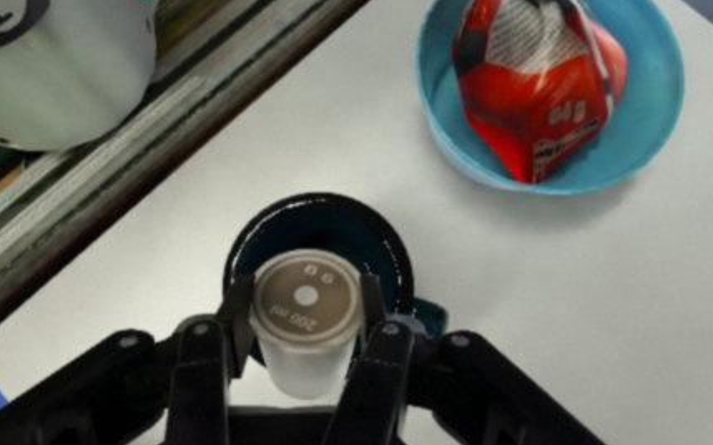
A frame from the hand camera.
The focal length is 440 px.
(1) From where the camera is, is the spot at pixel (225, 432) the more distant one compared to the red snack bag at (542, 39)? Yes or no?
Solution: No
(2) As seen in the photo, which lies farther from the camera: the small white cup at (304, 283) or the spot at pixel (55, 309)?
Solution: The spot at pixel (55, 309)
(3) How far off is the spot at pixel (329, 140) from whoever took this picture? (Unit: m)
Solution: Around 0.356 metres
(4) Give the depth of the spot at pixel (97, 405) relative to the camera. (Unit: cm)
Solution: Around 11.4 centimetres
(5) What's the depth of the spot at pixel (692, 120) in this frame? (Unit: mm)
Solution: Around 373 millimetres
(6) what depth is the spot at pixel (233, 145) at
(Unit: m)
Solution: Around 0.352 metres
